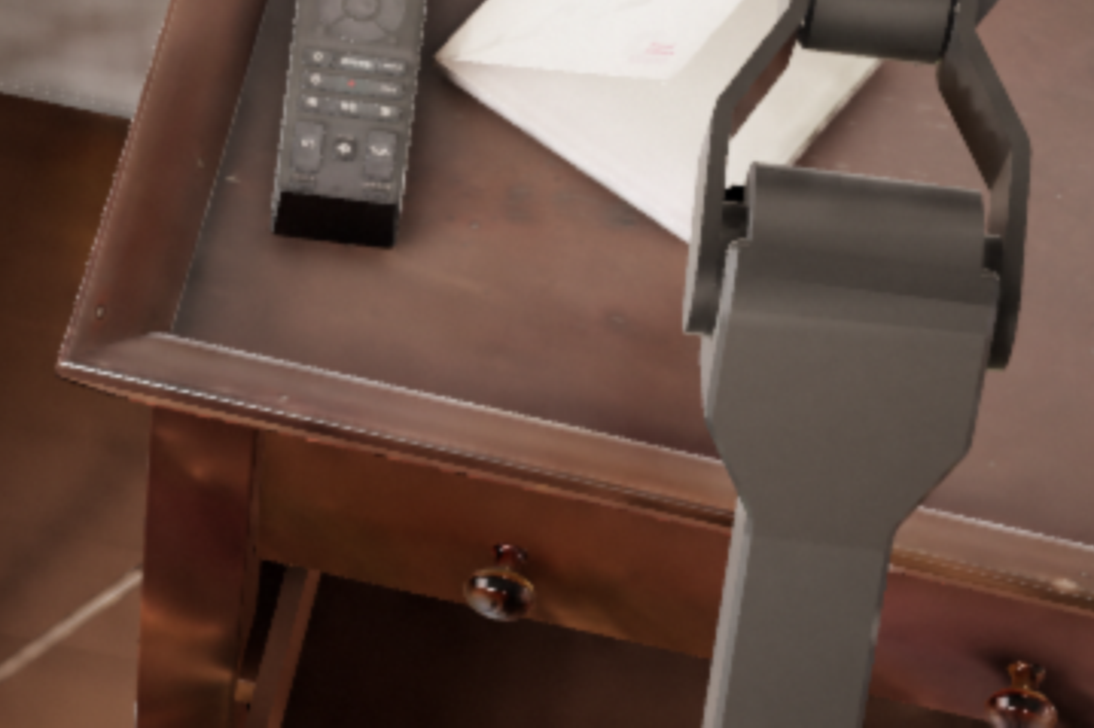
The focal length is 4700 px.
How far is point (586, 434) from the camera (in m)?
1.594
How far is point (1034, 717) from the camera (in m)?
1.663
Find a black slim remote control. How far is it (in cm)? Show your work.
Pixel: (376, 50)
Edge pixels: (295, 7), (423, 23)
Size in pixels = √((423 - 295)² + (23 - 7)²) = 129 px
True size ≈ 4.5 cm
Depth = focal length × true size / size in pixels = 4700 × 4.5 / 129 = 164.0 cm
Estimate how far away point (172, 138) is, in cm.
162.3
